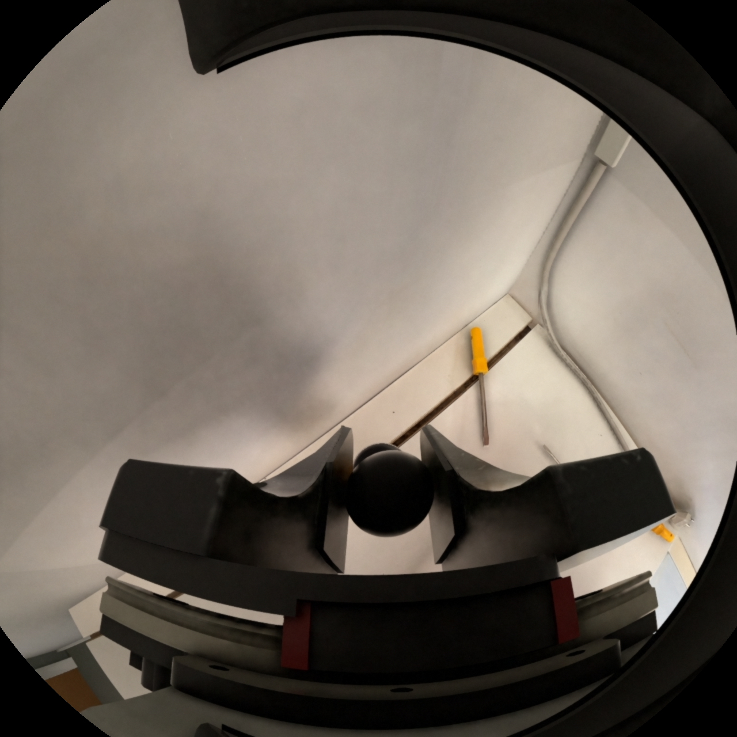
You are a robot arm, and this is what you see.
(1) Can you estimate how far the yellow flat-head screwdriver @ 483,370 is from the point at 345,543? Reply in plain English.
Solution: About 0.261 m, straight-line.
(2) Determine the distance from the point at 294,478 to the point at 170,566. Reply in plain English.
Solution: I'd say 0.057 m.
(3) Of the grey power cord @ 589,183 and the black rounded cylinder @ 377,488, which lies nearer to the camera? Reply in plain English.
Solution: It looks like the black rounded cylinder is nearer.
(4) Camera-to-point at 292,479 range? Reply in plain English.
Solution: I'd estimate 0.081 m.
